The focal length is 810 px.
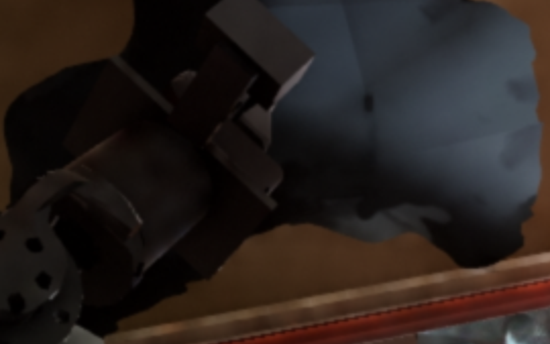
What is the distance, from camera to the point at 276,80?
1.056ft

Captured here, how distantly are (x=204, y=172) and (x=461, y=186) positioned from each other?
214 millimetres

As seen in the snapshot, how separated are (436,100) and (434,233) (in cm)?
9.7

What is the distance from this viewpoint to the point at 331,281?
696mm

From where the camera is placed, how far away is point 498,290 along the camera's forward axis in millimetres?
517

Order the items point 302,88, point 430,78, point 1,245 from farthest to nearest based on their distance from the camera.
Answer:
point 430,78, point 302,88, point 1,245

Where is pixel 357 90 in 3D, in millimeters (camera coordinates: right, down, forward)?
(51, -50, 502)

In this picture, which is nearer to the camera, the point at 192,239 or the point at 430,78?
the point at 192,239

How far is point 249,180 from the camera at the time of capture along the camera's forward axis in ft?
1.23

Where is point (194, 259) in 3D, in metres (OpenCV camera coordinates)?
(-0.040, 0.044, 0.409)

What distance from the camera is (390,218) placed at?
543 mm

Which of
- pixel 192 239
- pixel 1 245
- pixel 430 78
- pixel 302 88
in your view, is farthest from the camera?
pixel 430 78

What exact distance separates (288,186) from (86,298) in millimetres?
196

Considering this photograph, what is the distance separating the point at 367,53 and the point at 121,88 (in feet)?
0.63

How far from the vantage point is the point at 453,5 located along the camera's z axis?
0.56 meters

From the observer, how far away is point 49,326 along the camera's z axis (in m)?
0.28

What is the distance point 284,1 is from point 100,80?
0.540ft

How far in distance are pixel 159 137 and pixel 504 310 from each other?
265 mm

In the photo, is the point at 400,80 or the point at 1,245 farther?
the point at 400,80

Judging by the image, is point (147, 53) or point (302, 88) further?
point (147, 53)

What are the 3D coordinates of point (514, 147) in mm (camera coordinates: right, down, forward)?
(163, -17, 549)

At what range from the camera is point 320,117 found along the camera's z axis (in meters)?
0.49

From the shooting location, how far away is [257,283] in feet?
2.28
